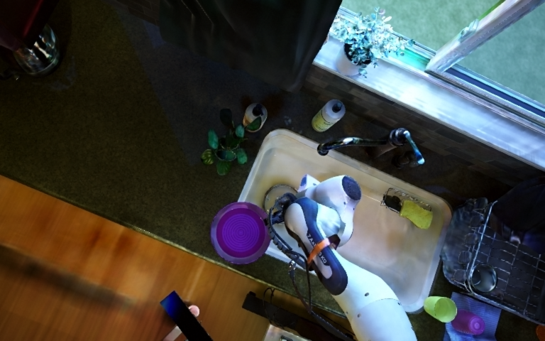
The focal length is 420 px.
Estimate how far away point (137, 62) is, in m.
1.35
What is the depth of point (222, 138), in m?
1.30
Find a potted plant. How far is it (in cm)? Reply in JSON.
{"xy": [358, 55], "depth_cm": 103.8}
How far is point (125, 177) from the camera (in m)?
1.30
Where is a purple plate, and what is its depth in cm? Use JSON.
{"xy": [227, 228], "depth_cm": 127.0}
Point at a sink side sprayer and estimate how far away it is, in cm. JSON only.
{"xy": [410, 158], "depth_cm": 131.6}
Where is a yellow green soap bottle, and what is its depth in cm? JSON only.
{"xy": [328, 119], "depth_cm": 126.2}
